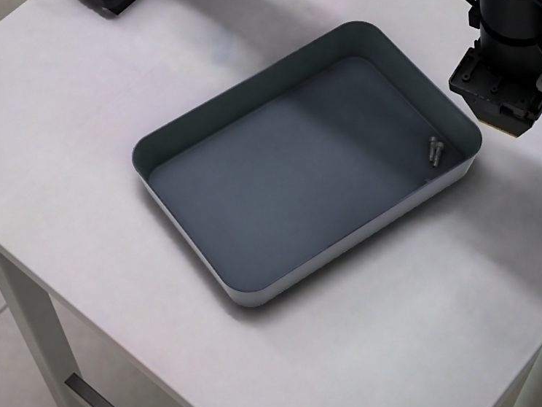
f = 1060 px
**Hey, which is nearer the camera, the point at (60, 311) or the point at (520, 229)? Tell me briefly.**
Closer: the point at (520, 229)

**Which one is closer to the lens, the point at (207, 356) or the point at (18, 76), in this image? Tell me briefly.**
The point at (207, 356).

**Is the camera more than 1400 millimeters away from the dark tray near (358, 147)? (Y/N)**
N

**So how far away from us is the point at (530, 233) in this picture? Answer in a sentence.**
The camera is 914 millimeters from the point at (530, 233).

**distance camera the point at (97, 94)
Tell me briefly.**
Around 1000 millimeters.

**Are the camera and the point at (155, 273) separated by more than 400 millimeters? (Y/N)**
Y

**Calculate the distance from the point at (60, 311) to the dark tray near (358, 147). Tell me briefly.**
About 885 millimeters apart.

